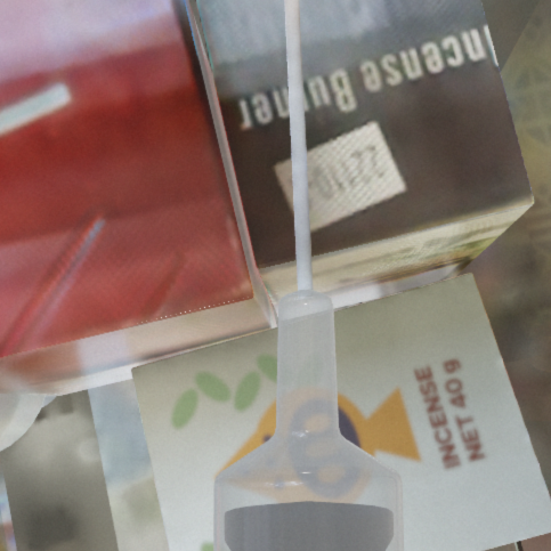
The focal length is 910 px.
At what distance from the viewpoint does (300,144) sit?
9.6 centimetres

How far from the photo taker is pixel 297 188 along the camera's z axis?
95 millimetres

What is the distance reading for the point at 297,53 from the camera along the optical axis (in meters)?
0.098

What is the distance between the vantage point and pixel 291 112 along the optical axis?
0.097 metres

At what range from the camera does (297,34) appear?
0.323ft

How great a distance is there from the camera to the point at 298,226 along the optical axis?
0.309 feet

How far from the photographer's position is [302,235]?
0.094 m
